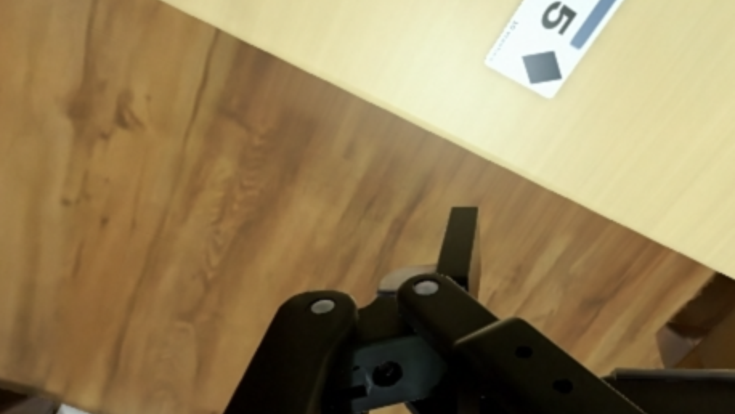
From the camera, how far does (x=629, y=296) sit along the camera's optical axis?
39.04 inches

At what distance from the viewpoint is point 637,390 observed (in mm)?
86

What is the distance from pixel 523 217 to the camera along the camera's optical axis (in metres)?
0.935

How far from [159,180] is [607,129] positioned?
802 millimetres

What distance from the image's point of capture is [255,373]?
101mm

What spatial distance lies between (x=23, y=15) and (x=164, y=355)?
643mm

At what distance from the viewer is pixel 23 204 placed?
109.0 cm

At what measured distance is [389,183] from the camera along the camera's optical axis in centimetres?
94.5

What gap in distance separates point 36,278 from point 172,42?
21.10 inches

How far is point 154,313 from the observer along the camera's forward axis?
3.916 ft

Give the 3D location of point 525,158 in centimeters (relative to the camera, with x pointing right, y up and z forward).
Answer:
(10.8, 3.3, 37.7)

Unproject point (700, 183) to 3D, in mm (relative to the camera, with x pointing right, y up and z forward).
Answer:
(229, 15, 362)

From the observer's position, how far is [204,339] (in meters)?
1.215
